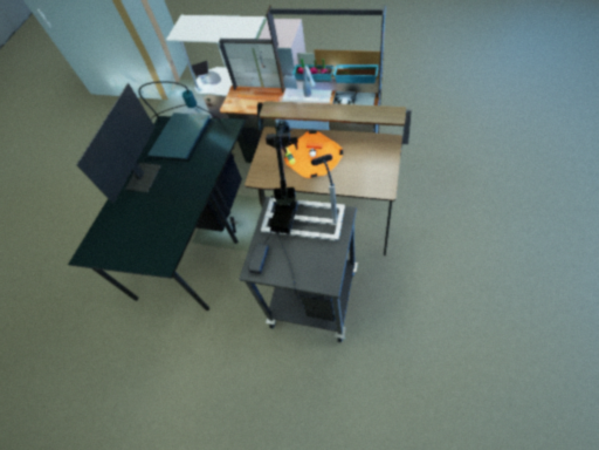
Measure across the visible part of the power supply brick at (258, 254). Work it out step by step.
Actual size ≈ 14.4 cm
Opposite edges: (254, 272), (262, 243)
Size in pixels = sqrt((262 - 254)^2 + (272 - 243)^2) = 30 px
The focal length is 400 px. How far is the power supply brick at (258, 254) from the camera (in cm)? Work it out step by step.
Depth = focal length * actual size / size in pixels = 400 * 14.4 / 30 = 192.0 cm
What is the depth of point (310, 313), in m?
2.265
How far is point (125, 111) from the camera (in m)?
2.137
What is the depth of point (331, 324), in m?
2.293
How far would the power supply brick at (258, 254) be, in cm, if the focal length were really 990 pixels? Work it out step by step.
Depth = focal length * actual size / size in pixels = 990 * 14.4 / 30 = 475.2 cm
